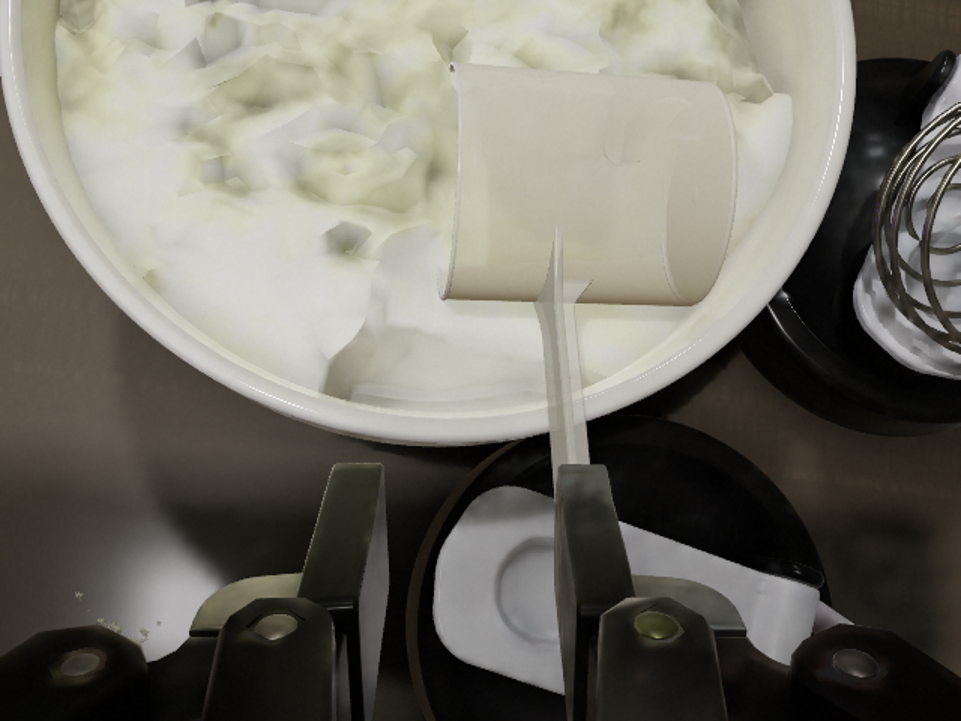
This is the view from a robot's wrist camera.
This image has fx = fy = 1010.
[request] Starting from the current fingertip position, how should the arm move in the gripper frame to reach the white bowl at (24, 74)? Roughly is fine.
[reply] Head 0.08 m left, 0.06 m up and 0.06 m forward.
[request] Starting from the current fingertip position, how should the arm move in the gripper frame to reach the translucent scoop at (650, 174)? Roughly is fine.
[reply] Head 0.03 m right, 0.04 m up and 0.04 m forward.
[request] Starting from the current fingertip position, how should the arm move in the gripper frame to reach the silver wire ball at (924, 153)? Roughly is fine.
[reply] Head 0.08 m right, 0.05 m up and 0.05 m forward.
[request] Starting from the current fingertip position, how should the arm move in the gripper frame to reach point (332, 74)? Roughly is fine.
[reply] Head 0.03 m left, 0.06 m up and 0.07 m forward.
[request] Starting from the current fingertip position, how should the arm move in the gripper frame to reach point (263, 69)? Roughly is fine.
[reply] Head 0.04 m left, 0.06 m up and 0.07 m forward.
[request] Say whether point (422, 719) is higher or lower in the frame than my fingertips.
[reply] In the frame, point (422, 719) appears lower than the fingertips.
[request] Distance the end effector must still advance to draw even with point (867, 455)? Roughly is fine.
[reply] 0.10 m ahead.
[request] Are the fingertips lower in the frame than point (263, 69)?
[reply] Yes.
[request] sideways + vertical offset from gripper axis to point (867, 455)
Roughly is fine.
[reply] To center point (867, 455) on the tool axis, the gripper moves 0.10 m right and 0.04 m down.
